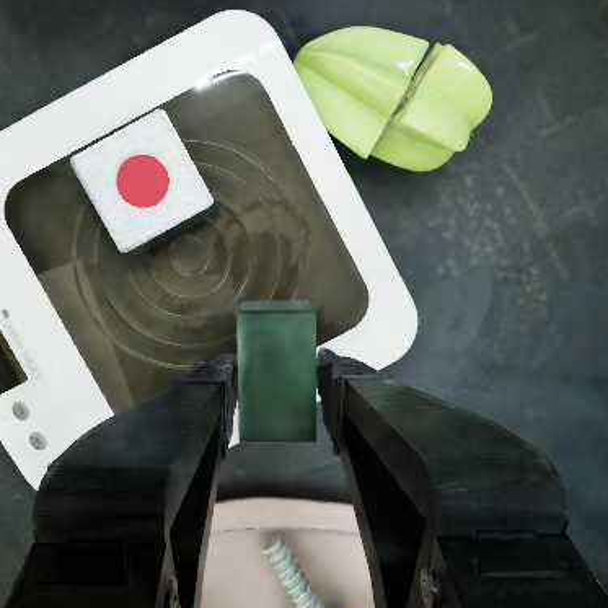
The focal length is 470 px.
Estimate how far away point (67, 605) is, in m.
0.061
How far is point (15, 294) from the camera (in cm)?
18.8
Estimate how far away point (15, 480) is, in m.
0.227
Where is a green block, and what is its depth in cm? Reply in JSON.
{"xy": [263, 406], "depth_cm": 13.1}
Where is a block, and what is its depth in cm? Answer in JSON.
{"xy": [127, 167], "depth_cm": 16.3}
